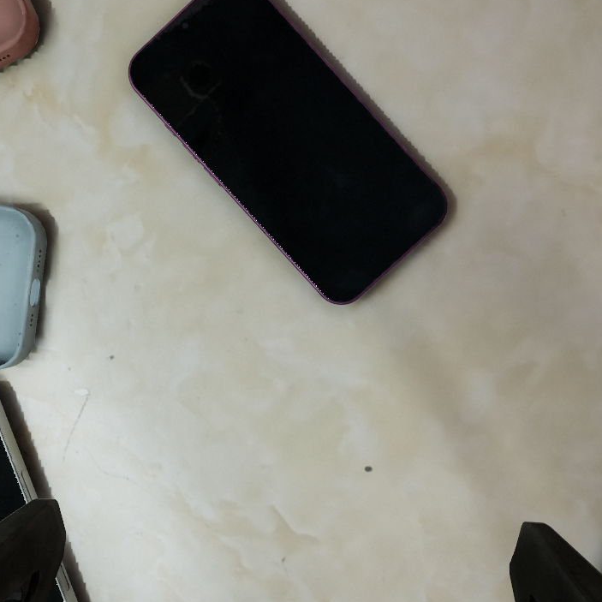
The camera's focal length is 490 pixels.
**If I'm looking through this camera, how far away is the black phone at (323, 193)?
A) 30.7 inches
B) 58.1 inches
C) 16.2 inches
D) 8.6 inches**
D)

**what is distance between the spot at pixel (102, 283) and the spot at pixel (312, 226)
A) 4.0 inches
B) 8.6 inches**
A)

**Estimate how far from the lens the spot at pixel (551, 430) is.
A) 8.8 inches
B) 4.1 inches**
A)

